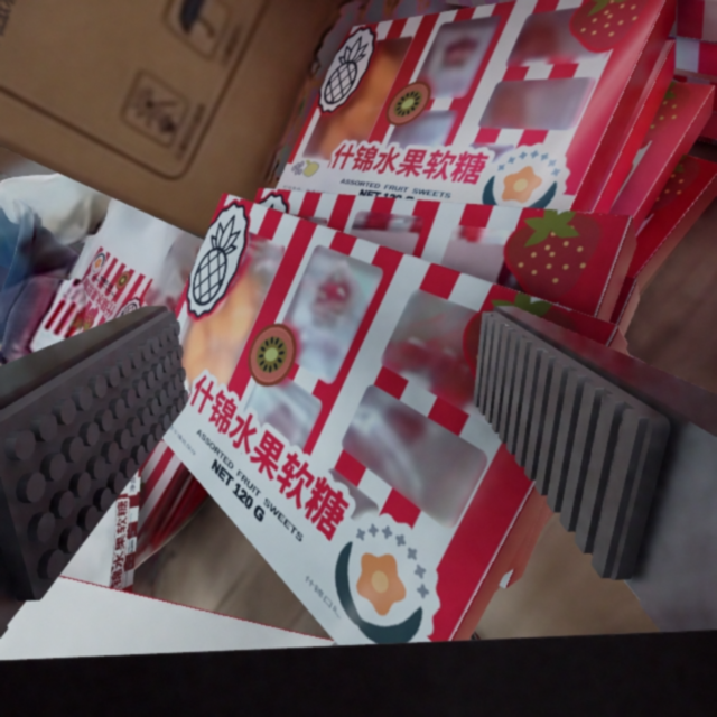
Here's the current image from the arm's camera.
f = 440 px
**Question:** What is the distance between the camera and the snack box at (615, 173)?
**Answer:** 21.5 centimetres

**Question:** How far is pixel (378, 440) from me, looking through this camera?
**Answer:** 15.3 centimetres

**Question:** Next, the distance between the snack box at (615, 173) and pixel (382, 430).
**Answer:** 17.4 centimetres

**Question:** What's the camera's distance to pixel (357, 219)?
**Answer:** 21.8 centimetres

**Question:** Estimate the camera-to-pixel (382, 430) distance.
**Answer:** 15.3 centimetres

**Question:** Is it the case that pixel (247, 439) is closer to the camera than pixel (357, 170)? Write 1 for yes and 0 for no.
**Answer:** 1

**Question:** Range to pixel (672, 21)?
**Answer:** 20.7 centimetres

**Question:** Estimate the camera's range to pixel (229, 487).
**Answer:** 19.4 centimetres

